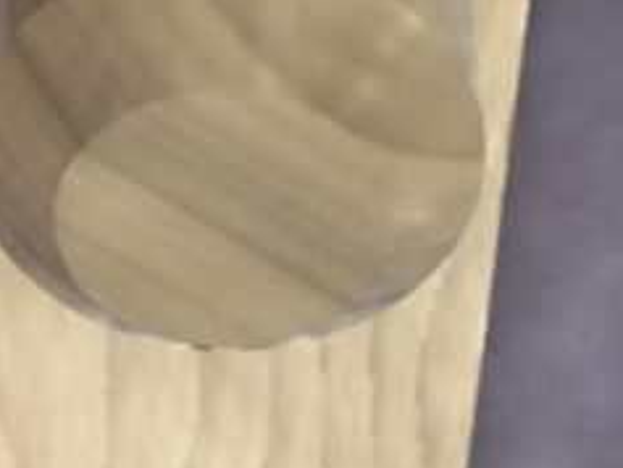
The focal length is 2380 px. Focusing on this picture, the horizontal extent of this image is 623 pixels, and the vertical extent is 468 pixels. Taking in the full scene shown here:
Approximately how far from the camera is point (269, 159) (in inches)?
2.40

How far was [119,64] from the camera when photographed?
0.197 ft

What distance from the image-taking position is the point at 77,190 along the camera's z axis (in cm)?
6.2

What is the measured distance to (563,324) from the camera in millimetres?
158

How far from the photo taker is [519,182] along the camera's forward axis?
15.0 centimetres

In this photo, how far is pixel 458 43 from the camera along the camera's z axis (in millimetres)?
63

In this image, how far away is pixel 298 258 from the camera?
0.208 ft
